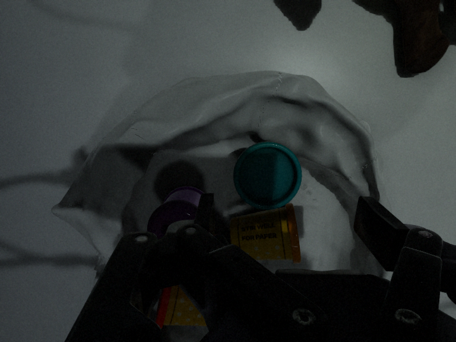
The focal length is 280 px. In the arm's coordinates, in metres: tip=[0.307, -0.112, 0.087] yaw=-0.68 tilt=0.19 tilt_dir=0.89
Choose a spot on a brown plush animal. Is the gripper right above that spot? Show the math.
Brown plush animal: pixel (422, 19)
Spot straight below the gripper: (270, 185)
Error right in the picture ≈ 0.116 m
Error up in the picture ≈ 0.129 m
Picture right, in the arm's axes = (cos(yaw), sin(yaw)) = (cos(-0.68), sin(-0.68)) = (0.778, -0.629)
Picture up, in the arm's axes = (-sin(yaw), cos(yaw)) = (0.629, 0.778)
Move = error right × picture right + error up × picture up = 0.116 × (0.778, -0.629) + 0.129 × (0.629, 0.778) = (0.171, 0.027) m
Target = tip + move = (0.307, -0.112) + (0.171, 0.027) = (0.478, -0.085) m
Length of the move = √(0.171² + 0.027²) = 0.173 m
Lined up (within 0.02 m)? 0.173 ≥ 0.02, so no
